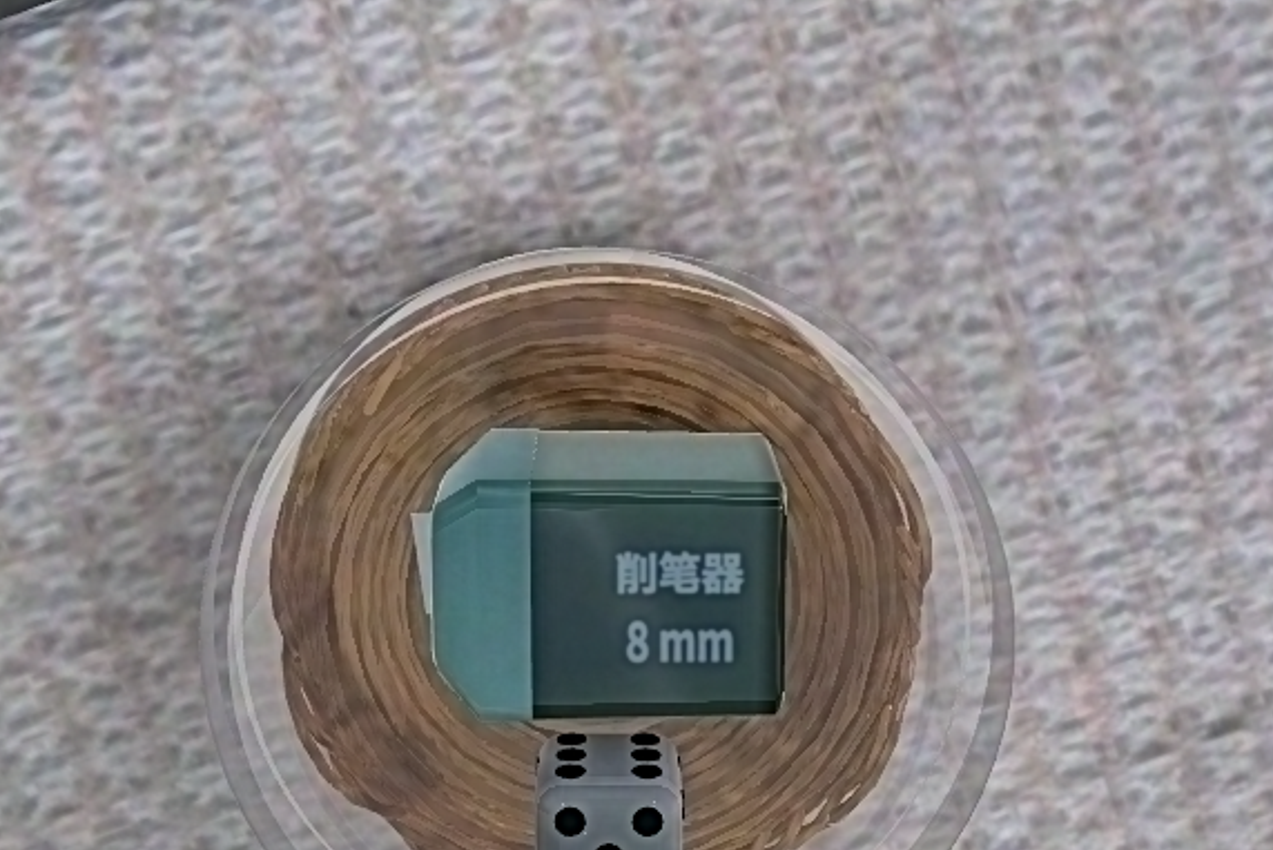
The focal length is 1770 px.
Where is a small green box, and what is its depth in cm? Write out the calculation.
Position in the image: (627, 547)
Opposite edges: (658, 433), (658, 718)
Size in pixels = 718 - 433 = 285 px
Physical size: about 2.9 cm
Depth = focal length * physical size / size in pixels = 1770 * 2.9 / 285 = 18.0 cm
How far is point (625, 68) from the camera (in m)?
0.246
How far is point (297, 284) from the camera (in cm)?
25.1
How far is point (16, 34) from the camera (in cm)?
24.5
